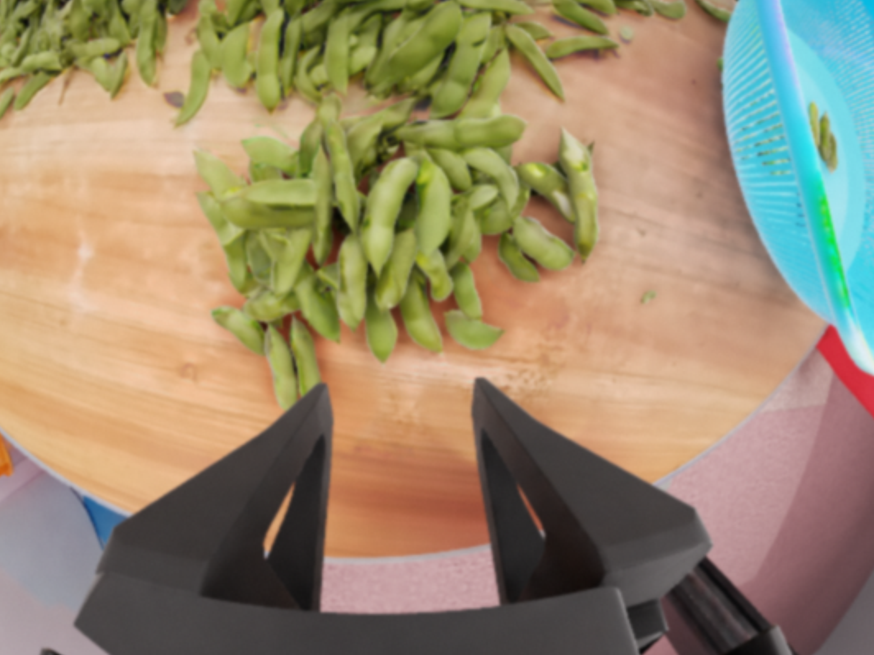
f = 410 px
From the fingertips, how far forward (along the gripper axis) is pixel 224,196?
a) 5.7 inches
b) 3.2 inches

b

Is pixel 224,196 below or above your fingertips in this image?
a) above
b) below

a

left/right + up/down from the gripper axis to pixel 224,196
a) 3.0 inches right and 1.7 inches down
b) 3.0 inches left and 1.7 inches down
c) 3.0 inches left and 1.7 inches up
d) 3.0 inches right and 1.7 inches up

c

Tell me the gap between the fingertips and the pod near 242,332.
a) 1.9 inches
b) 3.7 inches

b

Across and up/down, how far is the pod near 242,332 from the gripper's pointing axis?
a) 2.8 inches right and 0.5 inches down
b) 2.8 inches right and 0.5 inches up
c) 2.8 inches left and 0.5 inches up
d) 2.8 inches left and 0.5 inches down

d

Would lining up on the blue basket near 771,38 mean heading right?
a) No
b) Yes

b

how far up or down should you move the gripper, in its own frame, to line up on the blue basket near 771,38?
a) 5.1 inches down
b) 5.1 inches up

b

